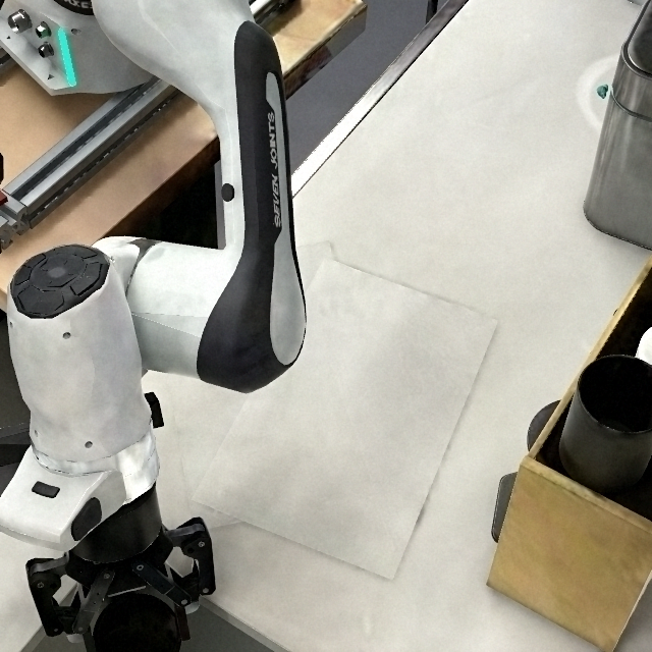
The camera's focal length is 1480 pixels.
depth of point (355, 272)
Report lengths in metres. Just the number. Answer: 1.40
What depth does the camera see point (114, 210) at, in metres? Just the number. Answer: 1.63
Which one is farther, camera-wise: the black canister @ (620, 451) or point (303, 98)? Answer: point (303, 98)
what is distance of point (112, 557) to the camera
Report lengths in metres. Just the number. Answer: 1.09
how far between the black canister @ (620, 451) and point (137, 82)
Report lengths in metres. Just the number. Answer: 0.85
Along the camera's depth axis, how much farther is point (137, 82) than point (492, 436), in metres? Just the number. Answer: 0.35
